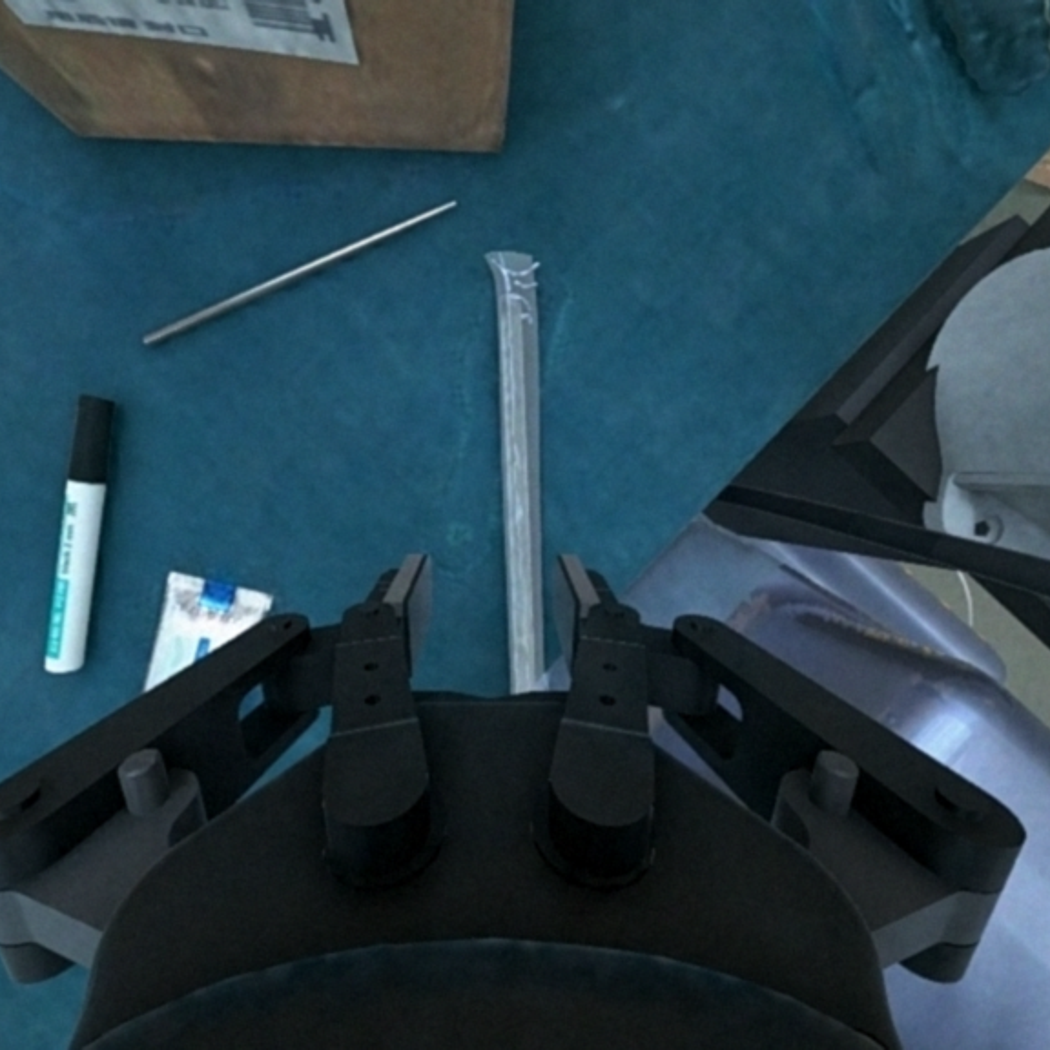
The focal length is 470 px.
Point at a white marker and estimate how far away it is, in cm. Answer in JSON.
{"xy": [70, 644], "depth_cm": 24.9}
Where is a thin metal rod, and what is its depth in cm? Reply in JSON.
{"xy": [203, 314], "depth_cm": 24.6}
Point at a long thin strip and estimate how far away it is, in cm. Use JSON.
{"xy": [524, 301], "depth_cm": 23.8}
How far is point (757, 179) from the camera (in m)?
0.25
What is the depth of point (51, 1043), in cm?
27.7
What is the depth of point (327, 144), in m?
0.24
